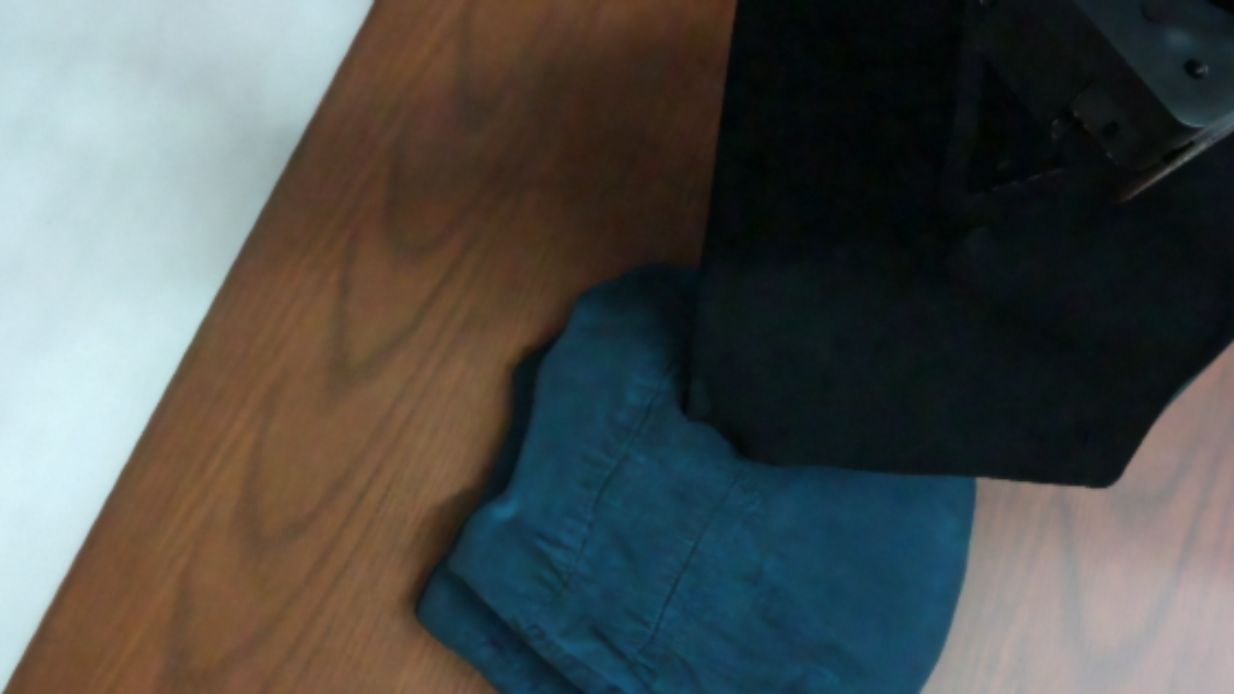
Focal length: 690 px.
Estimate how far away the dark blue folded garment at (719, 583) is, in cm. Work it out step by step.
Real span ~ 24.8 cm
Edge pixels: (492, 472), (925, 684)
Span in the image = sqrt((925 - 492)**2 + (684 - 472)**2) = 482 px
Depth = focal length * real span / span in the image = 690 * 24.8 / 482 = 35.5 cm
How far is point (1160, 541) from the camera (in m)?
0.392
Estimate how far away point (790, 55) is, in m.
0.263
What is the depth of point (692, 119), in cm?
46.8
